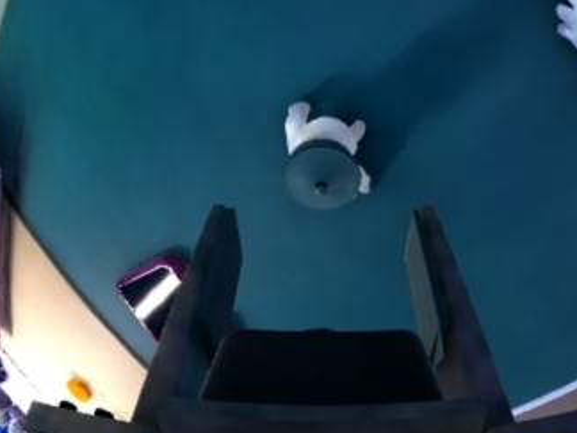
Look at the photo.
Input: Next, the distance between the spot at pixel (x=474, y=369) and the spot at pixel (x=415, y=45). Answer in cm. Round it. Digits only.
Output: 12
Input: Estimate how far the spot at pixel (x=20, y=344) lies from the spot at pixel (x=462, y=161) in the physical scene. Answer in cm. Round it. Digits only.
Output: 62
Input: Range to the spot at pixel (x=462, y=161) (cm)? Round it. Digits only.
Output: 17
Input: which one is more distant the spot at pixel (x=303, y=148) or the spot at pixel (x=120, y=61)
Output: spot at pixel (x=120, y=61)
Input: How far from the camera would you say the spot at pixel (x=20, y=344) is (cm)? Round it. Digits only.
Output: 54
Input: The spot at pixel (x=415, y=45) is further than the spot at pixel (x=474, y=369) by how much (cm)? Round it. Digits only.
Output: 7
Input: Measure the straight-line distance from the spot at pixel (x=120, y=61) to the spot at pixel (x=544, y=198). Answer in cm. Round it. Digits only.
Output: 22
